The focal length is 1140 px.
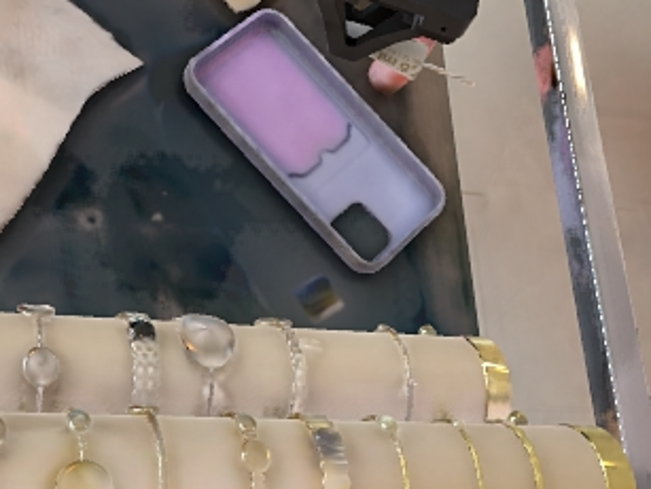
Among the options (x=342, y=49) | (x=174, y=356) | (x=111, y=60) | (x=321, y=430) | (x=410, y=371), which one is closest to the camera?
(x=321, y=430)

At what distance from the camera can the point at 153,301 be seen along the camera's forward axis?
0.571m

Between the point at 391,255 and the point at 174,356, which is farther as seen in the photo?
the point at 391,255

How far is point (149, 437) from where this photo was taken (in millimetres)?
352

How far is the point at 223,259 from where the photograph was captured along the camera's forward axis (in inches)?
23.40

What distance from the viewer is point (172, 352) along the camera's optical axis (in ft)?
1.416

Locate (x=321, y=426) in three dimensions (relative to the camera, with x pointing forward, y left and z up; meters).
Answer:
(0.377, 0.001, -0.060)

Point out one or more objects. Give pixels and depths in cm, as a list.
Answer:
- lilac phone case (291, 145): 63.4 cm

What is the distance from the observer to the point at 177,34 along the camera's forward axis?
63.4cm

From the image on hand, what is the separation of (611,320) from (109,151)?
26.5 cm

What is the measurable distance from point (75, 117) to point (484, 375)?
0.245 m

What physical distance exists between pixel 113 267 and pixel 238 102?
124 mm

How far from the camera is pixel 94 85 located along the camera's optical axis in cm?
58.9

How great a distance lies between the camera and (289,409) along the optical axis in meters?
0.445

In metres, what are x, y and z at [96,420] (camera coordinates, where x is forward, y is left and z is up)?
(0.354, 0.072, -0.055)

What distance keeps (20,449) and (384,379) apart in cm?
17.2

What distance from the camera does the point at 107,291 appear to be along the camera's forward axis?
1.847ft

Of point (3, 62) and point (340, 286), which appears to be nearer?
point (3, 62)
